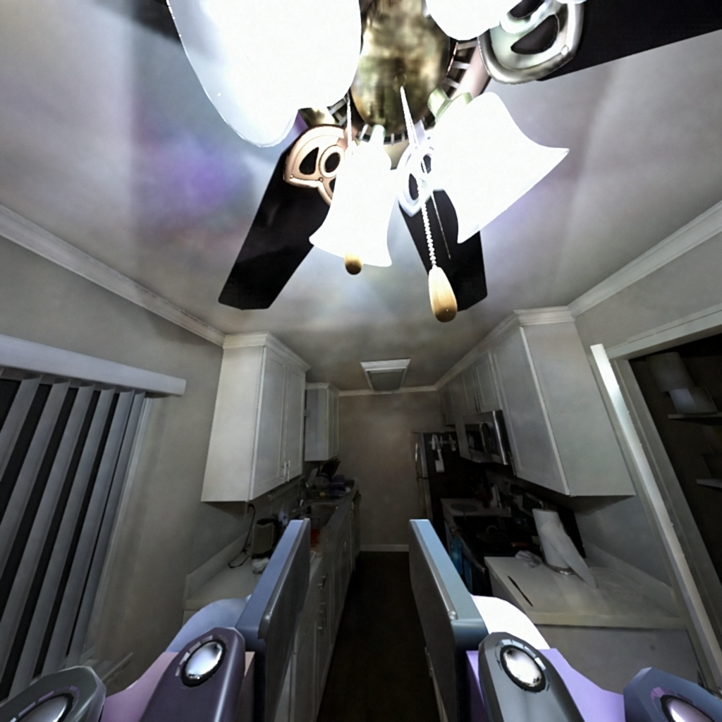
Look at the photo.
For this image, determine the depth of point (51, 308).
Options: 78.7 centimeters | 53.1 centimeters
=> 78.7 centimeters
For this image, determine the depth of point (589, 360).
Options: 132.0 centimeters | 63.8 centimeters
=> 132.0 centimeters
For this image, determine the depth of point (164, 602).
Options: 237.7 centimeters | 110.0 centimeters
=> 110.0 centimeters
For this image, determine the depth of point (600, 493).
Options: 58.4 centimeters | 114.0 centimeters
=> 114.0 centimeters
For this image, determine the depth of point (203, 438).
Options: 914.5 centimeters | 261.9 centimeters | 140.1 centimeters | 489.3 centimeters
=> 140.1 centimeters
